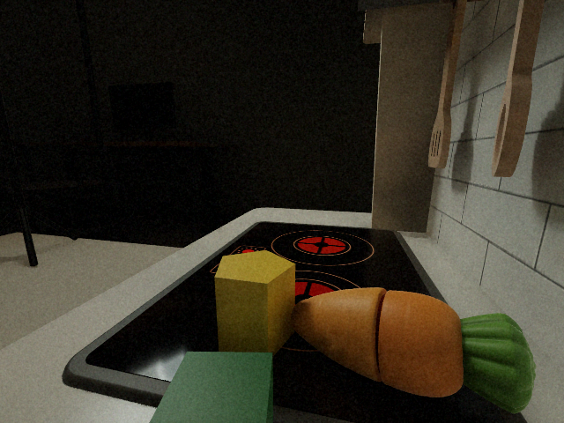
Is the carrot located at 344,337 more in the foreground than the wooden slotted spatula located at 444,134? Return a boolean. true
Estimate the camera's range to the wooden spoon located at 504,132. 12.8 centimetres
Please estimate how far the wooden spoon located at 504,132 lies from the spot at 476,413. 12.7 centimetres
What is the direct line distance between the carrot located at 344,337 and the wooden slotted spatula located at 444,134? 21.2 centimetres
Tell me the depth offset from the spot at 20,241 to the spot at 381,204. -33.9 centimetres
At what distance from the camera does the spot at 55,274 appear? 49.4 centimetres
